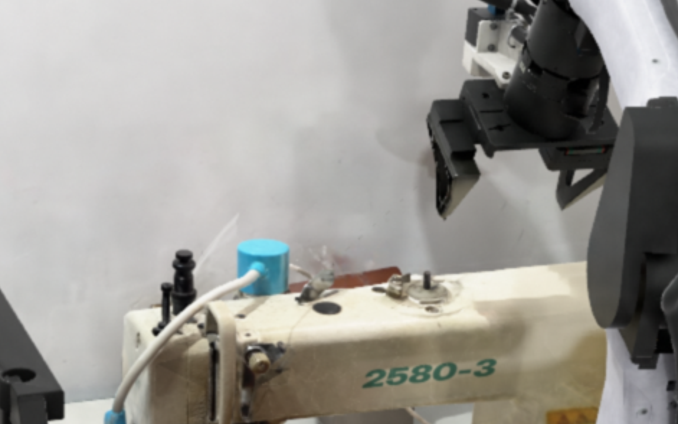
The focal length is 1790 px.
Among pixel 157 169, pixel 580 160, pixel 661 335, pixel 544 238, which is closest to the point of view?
pixel 661 335

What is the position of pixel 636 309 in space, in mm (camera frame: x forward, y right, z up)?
(967, 161, -53)

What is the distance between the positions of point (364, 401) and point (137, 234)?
38.8 centimetres

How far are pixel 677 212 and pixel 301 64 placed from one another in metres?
0.720

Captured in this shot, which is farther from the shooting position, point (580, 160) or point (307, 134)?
point (307, 134)

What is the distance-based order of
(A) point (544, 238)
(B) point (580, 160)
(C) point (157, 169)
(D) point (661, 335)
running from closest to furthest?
(D) point (661, 335)
(B) point (580, 160)
(C) point (157, 169)
(A) point (544, 238)

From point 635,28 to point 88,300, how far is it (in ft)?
2.468

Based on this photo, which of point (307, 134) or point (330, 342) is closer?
point (330, 342)

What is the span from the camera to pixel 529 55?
1.191 meters

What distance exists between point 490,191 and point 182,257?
534 millimetres

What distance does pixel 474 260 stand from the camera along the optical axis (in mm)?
1757

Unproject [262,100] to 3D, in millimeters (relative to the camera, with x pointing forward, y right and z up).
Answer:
(1617, -69, 101)

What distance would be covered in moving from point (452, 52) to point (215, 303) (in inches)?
20.12

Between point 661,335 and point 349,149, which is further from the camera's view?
point 349,149

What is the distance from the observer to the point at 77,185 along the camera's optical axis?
1.580 metres

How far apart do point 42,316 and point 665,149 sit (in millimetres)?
818

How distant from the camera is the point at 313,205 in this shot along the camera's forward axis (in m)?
1.672

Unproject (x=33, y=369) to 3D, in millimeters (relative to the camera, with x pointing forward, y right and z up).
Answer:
(1257, -215, -111)

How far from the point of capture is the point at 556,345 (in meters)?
1.345

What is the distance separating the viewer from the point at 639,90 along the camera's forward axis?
0.980 metres

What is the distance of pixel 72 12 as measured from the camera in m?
1.525

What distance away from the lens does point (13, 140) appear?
5.068ft

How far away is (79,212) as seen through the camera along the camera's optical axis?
5.216 ft
